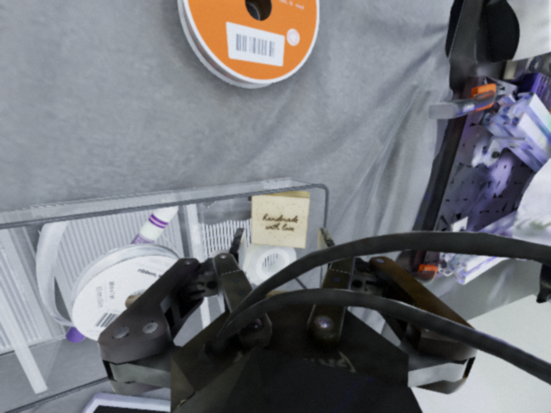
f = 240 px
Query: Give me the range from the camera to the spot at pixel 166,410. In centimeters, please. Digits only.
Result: 27
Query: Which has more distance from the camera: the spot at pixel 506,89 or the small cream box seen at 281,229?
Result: spot at pixel 506,89
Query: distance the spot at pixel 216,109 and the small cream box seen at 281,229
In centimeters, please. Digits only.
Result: 12
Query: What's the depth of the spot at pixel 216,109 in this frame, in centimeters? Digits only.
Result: 20
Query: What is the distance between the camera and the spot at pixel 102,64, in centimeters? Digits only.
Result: 16
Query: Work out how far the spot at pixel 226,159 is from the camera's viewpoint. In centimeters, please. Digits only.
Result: 21
